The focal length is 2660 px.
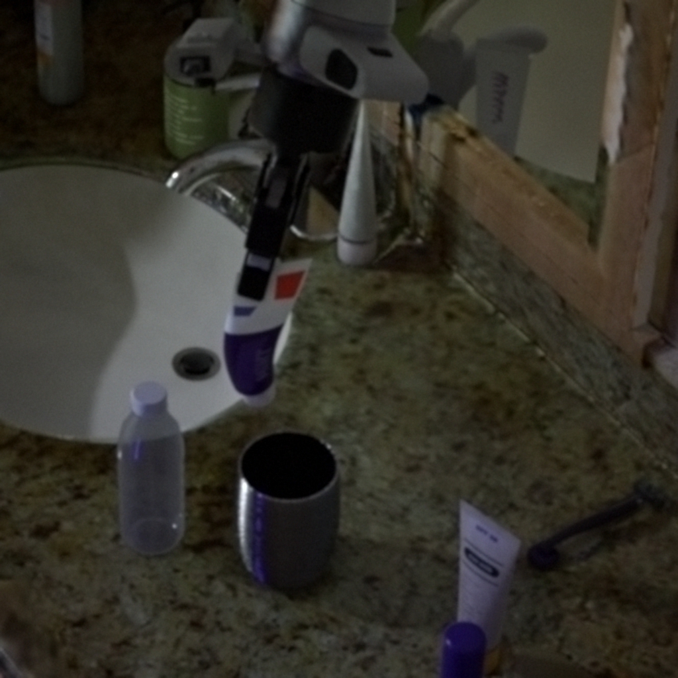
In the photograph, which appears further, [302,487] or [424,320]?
[424,320]

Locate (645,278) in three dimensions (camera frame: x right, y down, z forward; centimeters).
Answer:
(24.9, -4.9, 216.9)

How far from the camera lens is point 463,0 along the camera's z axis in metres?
2.249

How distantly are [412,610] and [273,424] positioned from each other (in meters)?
0.235

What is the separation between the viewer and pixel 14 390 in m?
2.478

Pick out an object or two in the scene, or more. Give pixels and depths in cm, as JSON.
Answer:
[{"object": "white squeeze tube", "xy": [483, 598], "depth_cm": 199.6}, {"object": "toothpaste tube", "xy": [245, 328], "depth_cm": 200.0}, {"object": "clear bottle", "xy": [159, 477], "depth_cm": 207.0}, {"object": "tall bottle", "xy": [51, 55], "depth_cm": 252.4}, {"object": "silver cup", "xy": [285, 484], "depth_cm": 212.9}]

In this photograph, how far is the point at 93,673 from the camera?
204.2 centimetres

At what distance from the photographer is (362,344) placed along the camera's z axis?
7.632ft

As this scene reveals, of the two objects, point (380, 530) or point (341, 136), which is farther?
point (380, 530)

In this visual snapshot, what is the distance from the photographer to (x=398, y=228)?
2.444 meters

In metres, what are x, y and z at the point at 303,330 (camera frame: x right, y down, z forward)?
(-0.031, -0.007, 2.337)

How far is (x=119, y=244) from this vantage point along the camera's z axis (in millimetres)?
2579

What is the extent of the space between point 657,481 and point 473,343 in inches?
8.70

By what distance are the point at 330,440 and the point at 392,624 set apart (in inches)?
8.22

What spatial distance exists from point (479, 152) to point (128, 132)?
39.4cm

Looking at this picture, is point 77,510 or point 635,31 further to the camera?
point 77,510

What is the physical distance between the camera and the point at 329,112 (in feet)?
6.286

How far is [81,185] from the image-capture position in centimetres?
256.0
